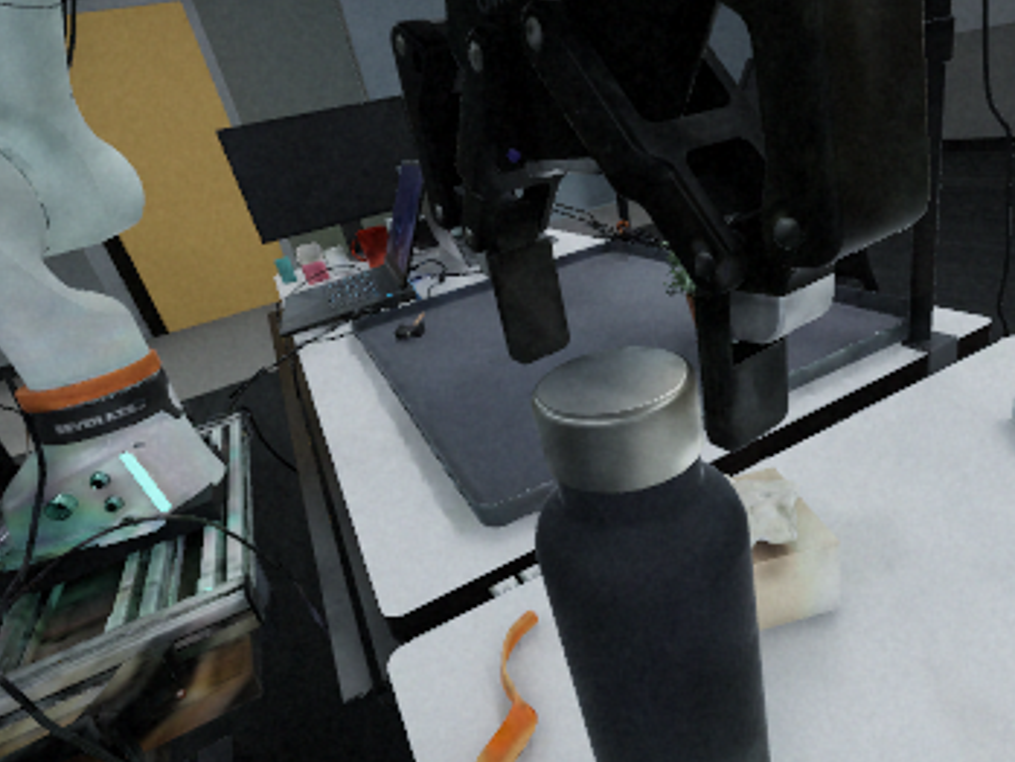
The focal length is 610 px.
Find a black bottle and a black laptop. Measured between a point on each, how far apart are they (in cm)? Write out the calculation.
Black bottle: pixel (629, 650), depth: about 18.3 cm
Black laptop: pixel (382, 289), depth: about 140.0 cm
Offset in the image plane: about 56.7 cm
Depth offset = 140.0 - 18.3 = 121.7 cm
Distance = sqrt(offset in the image plane^2 + depth offset^2) = sqrt(56.7^2 + 121.7^2) = 134.3 cm
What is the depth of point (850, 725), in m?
0.347
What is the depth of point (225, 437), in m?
0.922
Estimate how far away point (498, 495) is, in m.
0.601
